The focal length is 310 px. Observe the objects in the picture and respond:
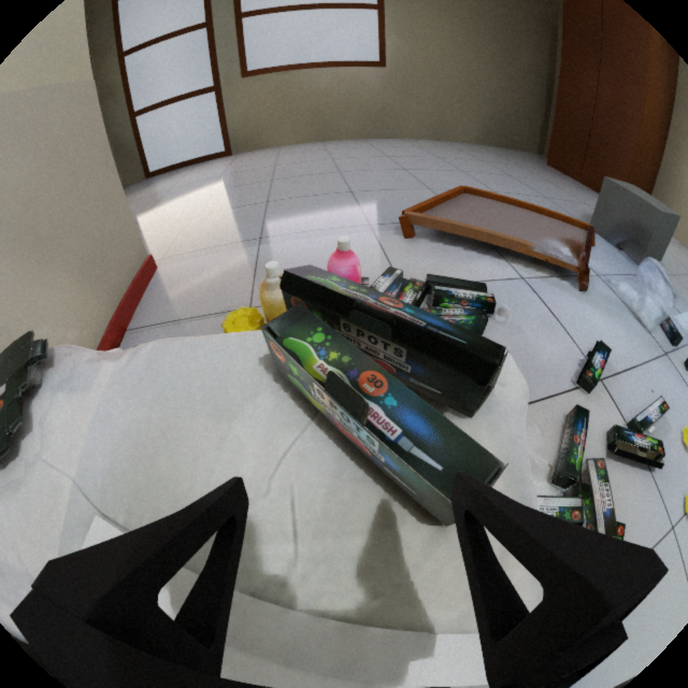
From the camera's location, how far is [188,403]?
7.98 inches

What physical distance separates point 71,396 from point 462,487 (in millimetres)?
307

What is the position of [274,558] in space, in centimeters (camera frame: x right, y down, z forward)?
(-3.7, 11.5, 13.2)

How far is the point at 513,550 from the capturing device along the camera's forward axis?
0.054m

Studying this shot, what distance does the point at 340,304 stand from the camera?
0.194 metres

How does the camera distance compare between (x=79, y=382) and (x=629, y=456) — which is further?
(x=629, y=456)

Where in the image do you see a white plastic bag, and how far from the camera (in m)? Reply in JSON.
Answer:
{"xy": [641, 295], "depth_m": 0.691}

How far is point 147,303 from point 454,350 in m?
0.935

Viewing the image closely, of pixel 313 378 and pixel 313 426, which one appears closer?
pixel 313 378

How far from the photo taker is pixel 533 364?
0.587 meters

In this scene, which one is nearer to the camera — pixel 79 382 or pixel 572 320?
pixel 79 382

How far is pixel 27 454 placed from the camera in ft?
0.480

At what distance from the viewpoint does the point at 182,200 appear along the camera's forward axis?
1.508 m

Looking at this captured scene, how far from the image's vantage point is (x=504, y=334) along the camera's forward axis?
65.3 cm

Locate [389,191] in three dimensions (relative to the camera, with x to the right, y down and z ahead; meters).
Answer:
(0.217, -0.722, 1.316)

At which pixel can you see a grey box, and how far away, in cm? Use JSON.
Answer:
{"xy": [622, 202], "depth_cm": 88.7}

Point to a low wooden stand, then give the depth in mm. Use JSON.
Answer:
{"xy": [459, 202], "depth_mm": 1075}

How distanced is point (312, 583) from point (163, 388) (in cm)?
17.8

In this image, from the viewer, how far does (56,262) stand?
44.7 centimetres

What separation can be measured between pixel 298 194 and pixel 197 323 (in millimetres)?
925
